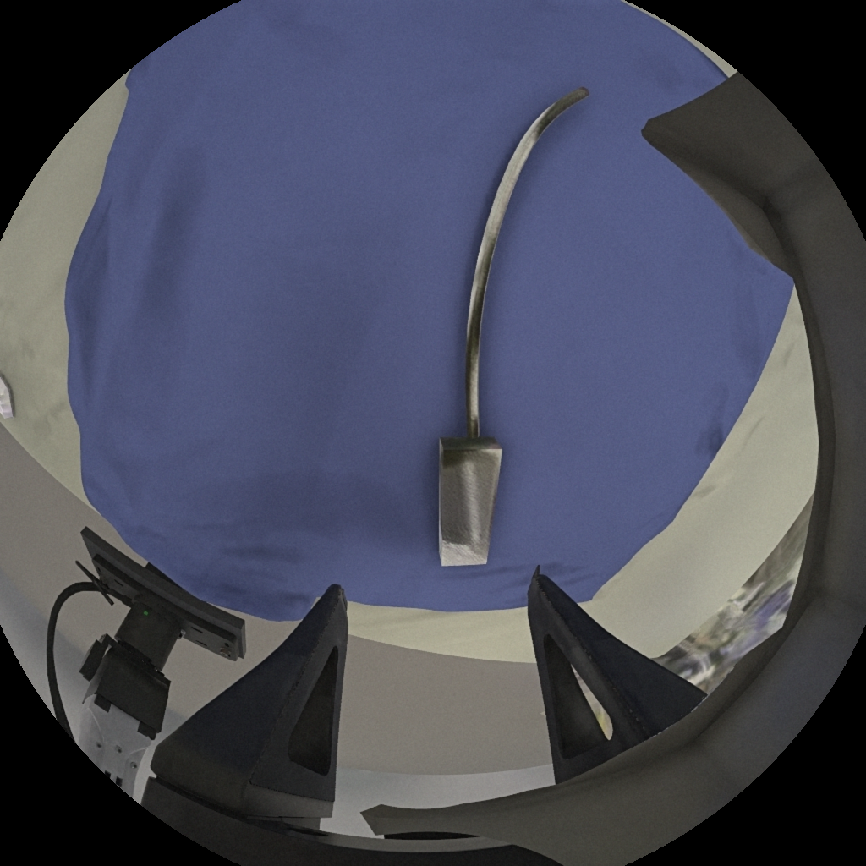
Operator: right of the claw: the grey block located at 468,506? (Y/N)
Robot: Y
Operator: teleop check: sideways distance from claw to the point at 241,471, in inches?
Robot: 3.8 inches to the left.
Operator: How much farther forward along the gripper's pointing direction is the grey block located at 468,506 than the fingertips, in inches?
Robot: About 2.1 inches, forward only.
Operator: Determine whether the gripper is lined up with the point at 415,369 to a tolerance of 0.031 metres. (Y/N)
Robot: N
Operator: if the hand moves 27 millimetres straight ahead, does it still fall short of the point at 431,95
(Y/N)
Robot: Y
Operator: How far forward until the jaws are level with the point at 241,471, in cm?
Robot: The point at 241,471: 6.1 centimetres.
